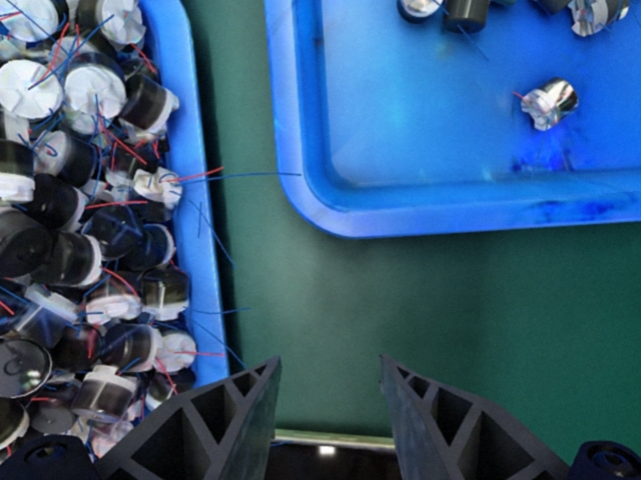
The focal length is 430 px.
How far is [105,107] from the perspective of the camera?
0.532 feet

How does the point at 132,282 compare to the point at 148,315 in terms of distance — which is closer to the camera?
the point at 132,282

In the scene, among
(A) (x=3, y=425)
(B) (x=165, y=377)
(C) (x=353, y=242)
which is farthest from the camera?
(C) (x=353, y=242)

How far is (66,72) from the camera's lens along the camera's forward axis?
17.2 centimetres

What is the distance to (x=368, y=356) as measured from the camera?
237 millimetres

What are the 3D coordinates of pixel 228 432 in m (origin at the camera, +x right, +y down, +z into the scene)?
(-0.015, 0.031, 0.070)

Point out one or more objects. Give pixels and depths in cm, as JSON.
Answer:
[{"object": "buzzer", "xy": [5, 242], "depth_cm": 13.3}]

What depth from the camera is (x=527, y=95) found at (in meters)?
0.202

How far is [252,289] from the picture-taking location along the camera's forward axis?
232mm

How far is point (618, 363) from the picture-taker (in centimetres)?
23.5

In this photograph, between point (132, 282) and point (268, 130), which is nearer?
point (132, 282)

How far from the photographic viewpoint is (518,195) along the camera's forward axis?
19.5 centimetres

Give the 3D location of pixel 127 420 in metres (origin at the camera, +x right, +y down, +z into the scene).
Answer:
(-0.099, 0.093, 0.224)

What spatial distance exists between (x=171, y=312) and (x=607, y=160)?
0.226 metres

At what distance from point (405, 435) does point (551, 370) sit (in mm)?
192

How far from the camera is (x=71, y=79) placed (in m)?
0.154

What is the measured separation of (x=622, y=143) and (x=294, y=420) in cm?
23.0
